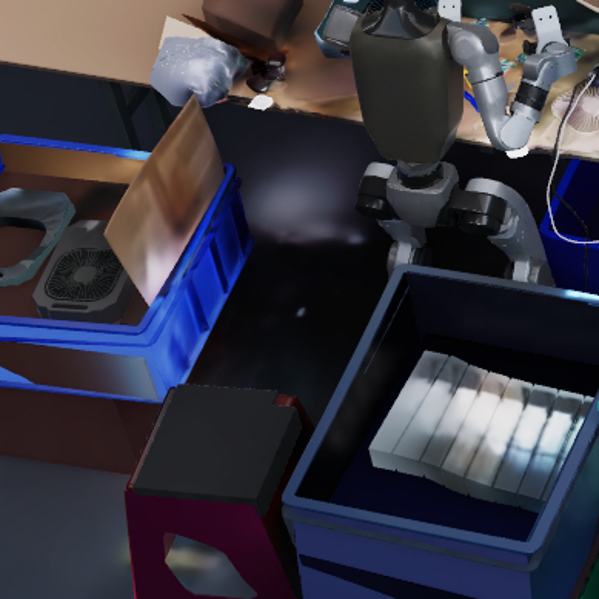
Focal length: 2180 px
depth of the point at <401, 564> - 3.9 meters
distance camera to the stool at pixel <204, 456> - 4.4 meters
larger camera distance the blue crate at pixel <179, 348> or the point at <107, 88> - The point at <107, 88>
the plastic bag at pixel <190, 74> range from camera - 4.7 meters
